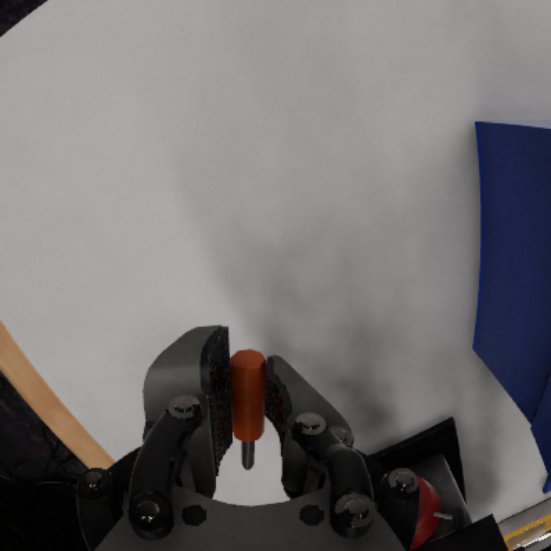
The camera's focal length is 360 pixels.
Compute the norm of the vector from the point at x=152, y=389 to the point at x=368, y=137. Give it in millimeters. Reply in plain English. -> As the crow flies, the point at x=152, y=389 to the point at x=368, y=137 is 140 millimeters.
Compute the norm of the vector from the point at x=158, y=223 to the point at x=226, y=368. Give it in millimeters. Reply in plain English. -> As the crow flies, the point at x=158, y=223 to the point at x=226, y=368 is 83 millimeters.
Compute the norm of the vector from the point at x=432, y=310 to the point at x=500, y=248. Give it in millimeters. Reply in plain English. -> As the crow flies, the point at x=432, y=310 to the point at x=500, y=248 is 56 millimeters.
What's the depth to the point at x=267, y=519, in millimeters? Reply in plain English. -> Looking through the camera, the point at x=267, y=519 is about 64 millimeters away.
